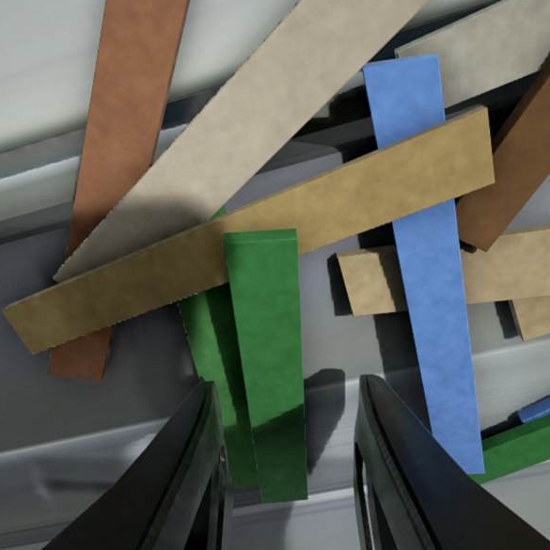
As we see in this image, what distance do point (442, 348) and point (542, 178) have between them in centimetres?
3.4

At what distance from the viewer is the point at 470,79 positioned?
75 mm

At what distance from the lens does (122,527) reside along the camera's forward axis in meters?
0.06

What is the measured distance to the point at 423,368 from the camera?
0.317ft

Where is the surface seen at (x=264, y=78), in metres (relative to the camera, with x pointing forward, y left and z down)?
(0.071, 0.001, -0.027)

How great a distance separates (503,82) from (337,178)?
0.091ft

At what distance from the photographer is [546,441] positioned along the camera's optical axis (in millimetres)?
111

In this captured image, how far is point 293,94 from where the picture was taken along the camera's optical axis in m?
0.07

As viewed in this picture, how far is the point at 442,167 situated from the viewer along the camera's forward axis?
0.241 feet

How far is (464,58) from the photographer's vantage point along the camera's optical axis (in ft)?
0.24

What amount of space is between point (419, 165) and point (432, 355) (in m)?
0.04

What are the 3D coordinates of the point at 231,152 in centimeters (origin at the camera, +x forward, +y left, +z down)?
(7.6, 0.6, -1.8)

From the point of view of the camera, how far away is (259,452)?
109 millimetres

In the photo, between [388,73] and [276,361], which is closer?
[388,73]

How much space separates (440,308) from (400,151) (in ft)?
0.10

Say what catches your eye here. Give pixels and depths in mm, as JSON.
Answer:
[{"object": "blue strip", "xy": [537, 410], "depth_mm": 112}, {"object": "golden tan bar", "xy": [318, 203], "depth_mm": 76}, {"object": "green bar", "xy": [278, 394], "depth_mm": 97}]
